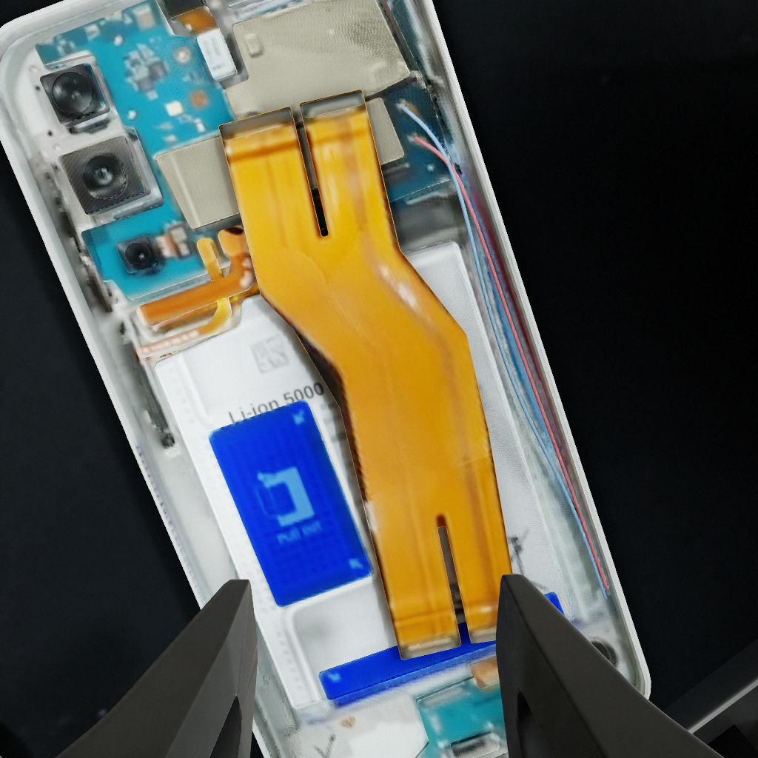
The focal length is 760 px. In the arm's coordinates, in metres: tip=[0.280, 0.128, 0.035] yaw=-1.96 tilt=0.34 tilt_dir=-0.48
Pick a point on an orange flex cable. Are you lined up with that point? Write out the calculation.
Orange flex cable: pixel (371, 337)
Going straight down, the gripper lands at: (368, 522)
Error right in the picture ≈ 0.001 m
Error up in the picture ≈ 0.034 m
Picture right, in the arm's axes = (cos(yaw), sin(yaw)) = (cos(-1.96), sin(-1.96)) = (-0.379, -0.925)
Picture up, in the arm's axes = (-sin(yaw), cos(yaw)) = (0.925, -0.379)
Move = error right × picture right + error up × picture up = 0.001 × (-0.379, -0.925) + 0.034 × (0.925, -0.379) = (0.031, -0.014) m
Target = tip + move = (0.280, 0.128) + (0.031, -0.014) = (0.311, 0.114) m
Length of the move = √(0.031² + (-0.014)²) = 0.034 m
Lined up (within 0.02 m)? 0.034 ≥ 0.02, so no
